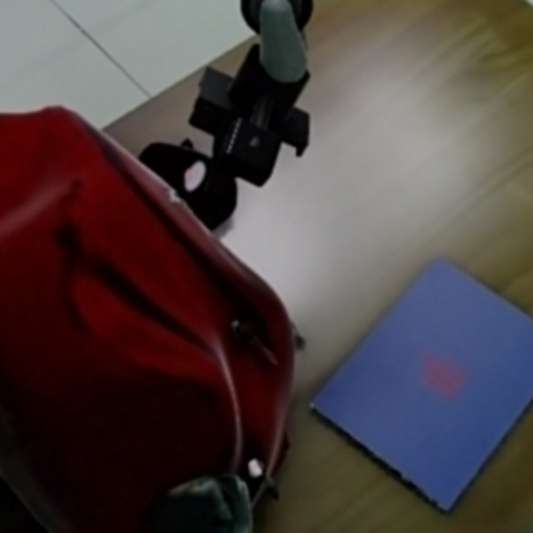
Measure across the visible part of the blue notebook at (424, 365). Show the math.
Real size ≈ 14.8 cm
Opposite edges: (374, 327), (508, 429)
Apparent size = √((508 - 374)² + (429 - 327)²) = 168 px
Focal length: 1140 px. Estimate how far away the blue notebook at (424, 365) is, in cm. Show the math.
Depth = focal length · real size / apparent size = 1140 · 14.8 / 168 = 100.4 cm
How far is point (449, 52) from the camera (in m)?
1.312
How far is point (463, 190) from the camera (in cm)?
120.0
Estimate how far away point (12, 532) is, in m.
1.009
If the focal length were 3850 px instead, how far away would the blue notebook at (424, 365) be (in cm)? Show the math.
Depth = focal length · real size / apparent size = 3850 · 14.8 / 168 = 339.2 cm
